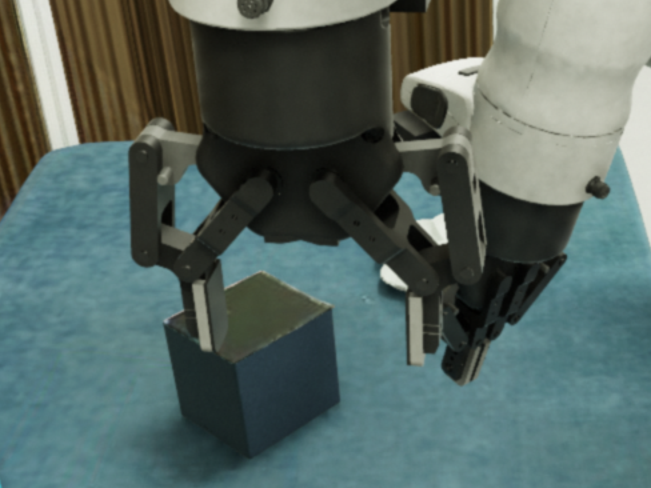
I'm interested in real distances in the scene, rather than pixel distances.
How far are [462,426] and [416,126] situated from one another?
328 mm

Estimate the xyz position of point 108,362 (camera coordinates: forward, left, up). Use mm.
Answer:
(1036, 200, -109)

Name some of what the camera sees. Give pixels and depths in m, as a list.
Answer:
- dark cube box (258, 367): 0.868 m

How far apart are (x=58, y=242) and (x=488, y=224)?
2.326 ft

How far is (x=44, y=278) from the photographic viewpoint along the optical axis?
3.865 feet

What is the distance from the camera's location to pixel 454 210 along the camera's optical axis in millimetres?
437

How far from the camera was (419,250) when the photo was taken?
47.2cm

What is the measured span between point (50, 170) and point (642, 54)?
3.177 feet

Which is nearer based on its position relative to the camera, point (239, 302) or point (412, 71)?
point (239, 302)

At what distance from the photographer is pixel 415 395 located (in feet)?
3.125

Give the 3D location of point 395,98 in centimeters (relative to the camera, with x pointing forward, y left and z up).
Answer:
(207.7, -12.9, 26.9)

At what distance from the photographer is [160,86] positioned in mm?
1803

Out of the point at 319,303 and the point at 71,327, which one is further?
the point at 71,327

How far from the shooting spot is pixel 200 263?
47.3cm

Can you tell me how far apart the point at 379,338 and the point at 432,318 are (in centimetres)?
56.2

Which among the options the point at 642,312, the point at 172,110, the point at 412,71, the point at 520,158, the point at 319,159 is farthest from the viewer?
the point at 412,71

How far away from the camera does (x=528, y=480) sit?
85.1cm

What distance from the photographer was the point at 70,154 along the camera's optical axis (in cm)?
144.3
